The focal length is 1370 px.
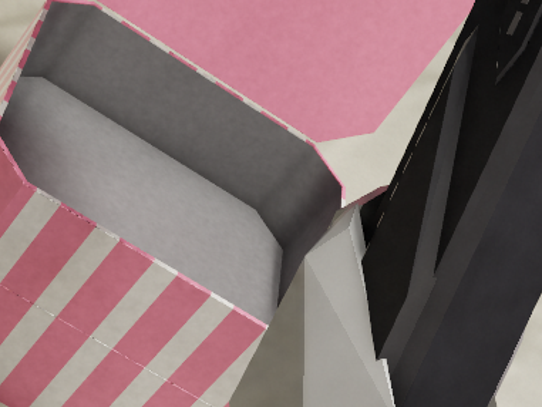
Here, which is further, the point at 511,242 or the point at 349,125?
the point at 349,125

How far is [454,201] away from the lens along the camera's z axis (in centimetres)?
45.2

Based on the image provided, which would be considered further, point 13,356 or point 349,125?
point 349,125

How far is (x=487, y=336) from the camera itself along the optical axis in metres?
0.46

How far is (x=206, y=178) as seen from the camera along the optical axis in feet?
2.96

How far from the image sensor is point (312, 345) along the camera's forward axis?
45.9 centimetres

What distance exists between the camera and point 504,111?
448 mm

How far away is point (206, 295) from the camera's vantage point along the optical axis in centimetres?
70.4

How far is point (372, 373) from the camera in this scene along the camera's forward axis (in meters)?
0.45

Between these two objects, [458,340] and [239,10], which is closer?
[458,340]

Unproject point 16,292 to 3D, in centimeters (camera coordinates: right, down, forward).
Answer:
(-13.3, 4.6, 71.1)

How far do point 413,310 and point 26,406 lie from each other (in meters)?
0.37

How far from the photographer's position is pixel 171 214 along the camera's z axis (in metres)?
0.85

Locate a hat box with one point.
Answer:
[78, 255]

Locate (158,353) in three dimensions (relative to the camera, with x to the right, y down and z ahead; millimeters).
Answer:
(-60, 80, 729)

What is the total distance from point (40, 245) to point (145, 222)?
5.53 inches

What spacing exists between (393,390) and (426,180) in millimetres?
70

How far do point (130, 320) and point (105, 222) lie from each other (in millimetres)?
101
